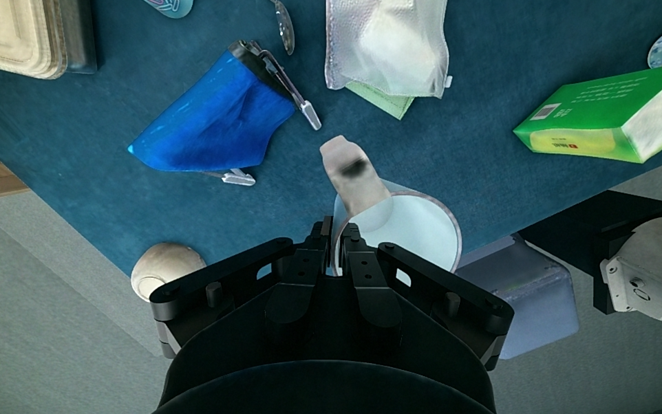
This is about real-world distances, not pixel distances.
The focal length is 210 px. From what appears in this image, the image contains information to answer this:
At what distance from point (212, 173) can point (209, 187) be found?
111 millimetres

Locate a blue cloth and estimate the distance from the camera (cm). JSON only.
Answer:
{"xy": [192, 129], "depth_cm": 18.5}

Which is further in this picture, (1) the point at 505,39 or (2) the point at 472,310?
(1) the point at 505,39

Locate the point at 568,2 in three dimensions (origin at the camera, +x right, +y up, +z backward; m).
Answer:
(0.336, 0.291, -0.273)

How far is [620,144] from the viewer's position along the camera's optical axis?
223 mm

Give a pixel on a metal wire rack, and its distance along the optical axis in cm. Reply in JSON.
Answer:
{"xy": [315, 122], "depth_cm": 30.1}

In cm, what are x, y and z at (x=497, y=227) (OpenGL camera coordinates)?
(32.4, -4.0, -39.3)

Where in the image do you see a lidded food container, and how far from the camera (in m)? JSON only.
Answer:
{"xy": [69, 42], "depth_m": 0.254}

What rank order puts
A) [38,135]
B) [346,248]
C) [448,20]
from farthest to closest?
[38,135], [448,20], [346,248]

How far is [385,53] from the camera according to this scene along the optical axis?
0.249 metres

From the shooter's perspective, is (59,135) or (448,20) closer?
(448,20)

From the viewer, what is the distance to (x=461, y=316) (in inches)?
3.00

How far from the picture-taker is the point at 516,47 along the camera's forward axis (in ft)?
0.957

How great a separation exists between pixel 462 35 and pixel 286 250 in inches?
15.29

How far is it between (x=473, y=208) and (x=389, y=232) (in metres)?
0.268

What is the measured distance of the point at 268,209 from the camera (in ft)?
1.225

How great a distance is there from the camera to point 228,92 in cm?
17.4

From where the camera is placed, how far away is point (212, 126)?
0.205 metres

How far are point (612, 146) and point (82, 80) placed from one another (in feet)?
2.298

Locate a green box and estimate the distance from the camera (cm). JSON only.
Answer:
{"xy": [655, 105], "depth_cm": 20.3}

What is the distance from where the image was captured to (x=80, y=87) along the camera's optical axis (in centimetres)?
30.6
